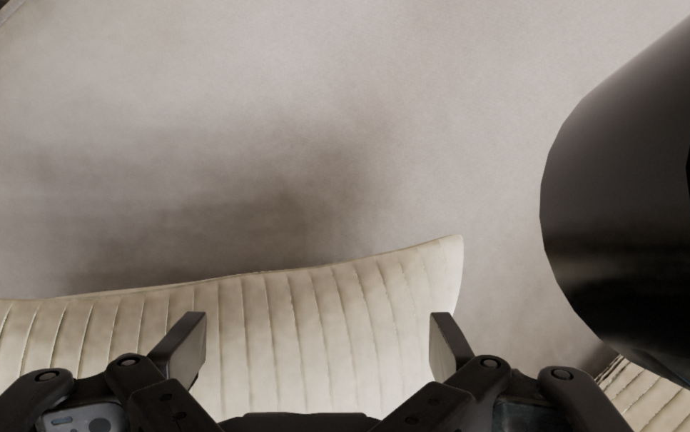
**Can you tell how far the spot at pixel [46, 338] is from the camera? Measure in m. Reply in plain English.**
It's about 0.214 meters away.

**Checking: how far is the spot at pixel [443, 354] from my camera right now? Measure in m. Reply in plain English.**
0.150 meters, roughly.

**Tell me which of the spot at pixel [64, 327] and the spot at pixel [490, 405] is more distant from the lens. Reply in plain English.**
The spot at pixel [64, 327] is more distant.

**From the camera, how far is the spot at pixel [634, 167]? Measure in m. Reply in plain English.**
About 0.017 meters from the camera.

**Kindly provide the distance between the spot at pixel [443, 354] and the spot at pixel [407, 279]. Measure in m. Reply in plain English.**
My estimate is 0.103 meters.

**What is the distance between the camera and the spot at pixel [88, 318]? Measure in m. Reply in plain English.**
0.225 meters or so.

